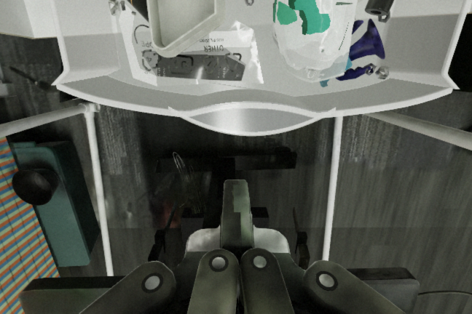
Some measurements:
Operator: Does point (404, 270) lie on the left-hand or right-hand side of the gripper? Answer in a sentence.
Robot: The lateral correction needed for point (404, 270) is to the right.
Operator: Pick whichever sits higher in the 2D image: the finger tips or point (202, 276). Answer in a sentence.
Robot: The finger tips are higher in the 2D image.
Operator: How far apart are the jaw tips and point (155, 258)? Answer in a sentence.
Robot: The gap between the jaw tips and point (155, 258) is about 0.317 meters.
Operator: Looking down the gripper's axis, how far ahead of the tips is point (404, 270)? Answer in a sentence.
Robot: To be level with point (404, 270), the gripper must still advance 0.123 meters.
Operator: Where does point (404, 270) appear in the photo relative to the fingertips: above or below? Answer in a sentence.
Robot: In the photo, point (404, 270) is below the fingertips.
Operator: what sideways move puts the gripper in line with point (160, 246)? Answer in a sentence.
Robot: Compared with the fingertips, point (160, 246) sits off to the side by 0.115 meters left.
